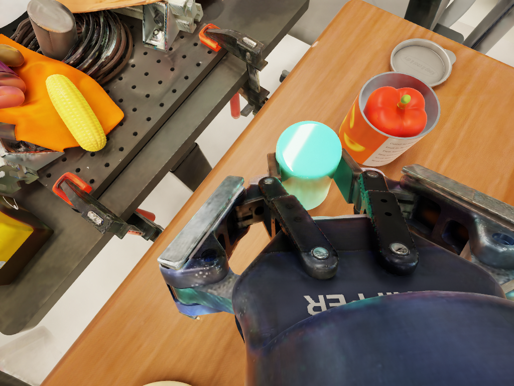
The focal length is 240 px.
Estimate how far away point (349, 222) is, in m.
0.10
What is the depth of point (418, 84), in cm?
20.1
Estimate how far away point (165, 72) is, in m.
0.32
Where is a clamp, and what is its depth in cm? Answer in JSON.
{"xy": [251, 51], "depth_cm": 28.4}
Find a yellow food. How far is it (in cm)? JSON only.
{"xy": [90, 130], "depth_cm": 26.5}
